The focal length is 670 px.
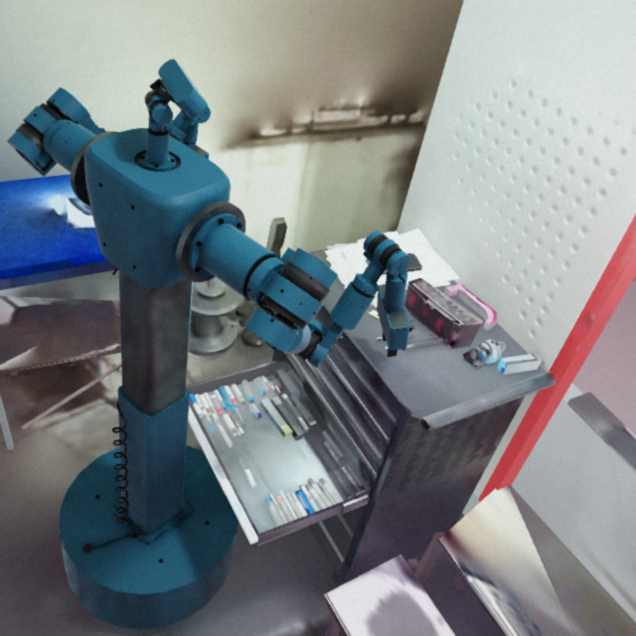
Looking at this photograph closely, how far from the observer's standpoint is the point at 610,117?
153.2 centimetres

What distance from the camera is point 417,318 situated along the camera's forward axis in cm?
192.1

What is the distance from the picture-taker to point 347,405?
194.1cm

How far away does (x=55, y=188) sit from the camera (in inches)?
101.65

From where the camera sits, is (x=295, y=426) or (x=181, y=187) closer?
(x=181, y=187)

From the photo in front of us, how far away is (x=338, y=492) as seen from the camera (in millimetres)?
1979

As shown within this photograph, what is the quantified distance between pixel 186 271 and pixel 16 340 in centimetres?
135.5

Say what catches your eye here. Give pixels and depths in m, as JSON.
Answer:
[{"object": "long grey bar", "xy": [476, 405], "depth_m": 1.668}, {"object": "open tool drawer", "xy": [262, 451], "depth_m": 2.045}, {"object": "shut drawer", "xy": [335, 403], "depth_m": 2.003}, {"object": "white board", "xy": [389, 601], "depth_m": 2.041}]

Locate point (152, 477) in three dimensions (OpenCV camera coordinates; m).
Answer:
(-0.464, 0.447, 1.889)

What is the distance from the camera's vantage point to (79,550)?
2011 mm

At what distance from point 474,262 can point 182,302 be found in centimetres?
91.5

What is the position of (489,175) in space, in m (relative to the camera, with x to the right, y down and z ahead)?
(0.482, -0.401, 1.893)

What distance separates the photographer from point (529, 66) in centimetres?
169.7

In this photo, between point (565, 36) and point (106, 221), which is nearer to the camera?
point (106, 221)

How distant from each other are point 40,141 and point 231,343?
169.3 centimetres

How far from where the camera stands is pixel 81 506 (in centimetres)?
211.9

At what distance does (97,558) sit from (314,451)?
2.345 feet

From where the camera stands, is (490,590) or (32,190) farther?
(32,190)
